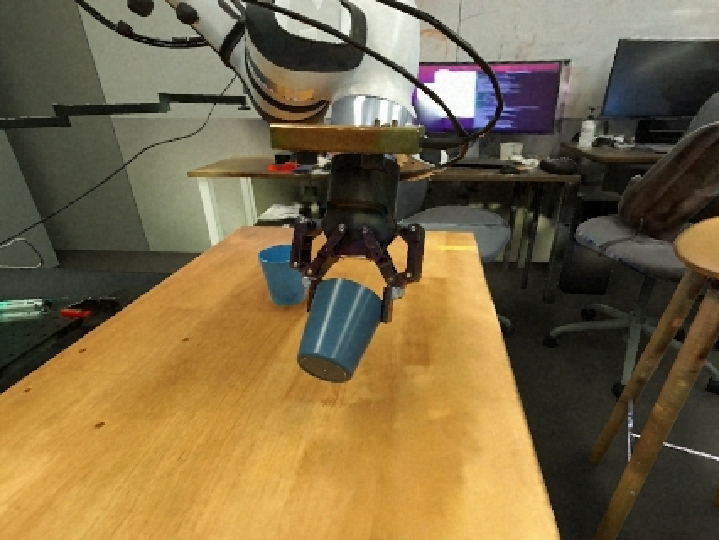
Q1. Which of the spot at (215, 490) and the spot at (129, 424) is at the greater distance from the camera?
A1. spot at (129, 424)

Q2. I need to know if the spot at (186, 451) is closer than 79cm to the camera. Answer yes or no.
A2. Yes.

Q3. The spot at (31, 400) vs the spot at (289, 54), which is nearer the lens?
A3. spot at (289, 54)

